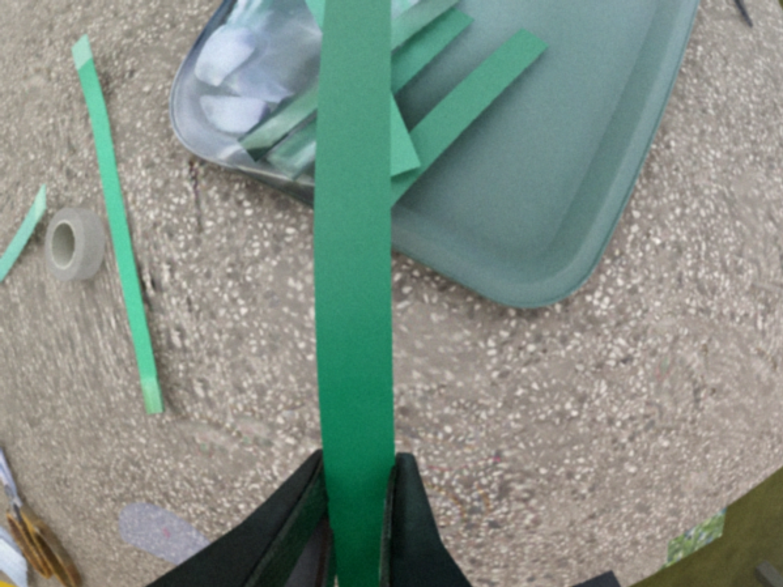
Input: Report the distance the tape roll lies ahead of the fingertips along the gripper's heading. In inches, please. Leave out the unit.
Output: 3.4
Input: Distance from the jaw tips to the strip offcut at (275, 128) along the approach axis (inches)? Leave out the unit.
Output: 3.8
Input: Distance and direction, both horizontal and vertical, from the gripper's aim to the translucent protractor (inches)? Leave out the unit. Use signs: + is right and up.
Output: (-5.7, -5.8)
